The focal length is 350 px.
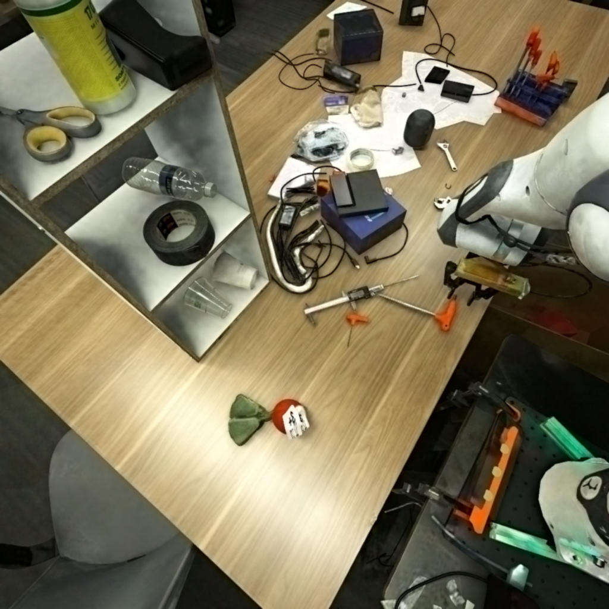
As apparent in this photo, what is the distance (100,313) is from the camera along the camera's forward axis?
1012mm

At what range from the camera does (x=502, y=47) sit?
4.814ft

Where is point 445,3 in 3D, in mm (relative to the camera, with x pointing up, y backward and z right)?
(1404, -1629, 655)

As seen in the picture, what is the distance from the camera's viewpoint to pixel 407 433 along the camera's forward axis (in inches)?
32.95

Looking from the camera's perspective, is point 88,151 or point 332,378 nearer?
point 88,151

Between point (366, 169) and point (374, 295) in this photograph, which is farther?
point (366, 169)

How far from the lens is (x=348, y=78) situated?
1.38 meters

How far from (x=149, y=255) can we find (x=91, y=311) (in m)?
0.45

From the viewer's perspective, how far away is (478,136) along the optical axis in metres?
1.25

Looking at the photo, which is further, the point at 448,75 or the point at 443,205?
the point at 448,75

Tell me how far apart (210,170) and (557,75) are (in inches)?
58.94

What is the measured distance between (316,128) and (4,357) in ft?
4.02

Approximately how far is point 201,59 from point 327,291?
656mm

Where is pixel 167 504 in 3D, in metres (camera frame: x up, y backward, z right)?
(-0.455, -0.795, -0.312)

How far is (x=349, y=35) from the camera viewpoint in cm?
136.3

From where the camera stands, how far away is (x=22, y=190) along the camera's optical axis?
1.290ft

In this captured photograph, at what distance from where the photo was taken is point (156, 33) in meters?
0.43
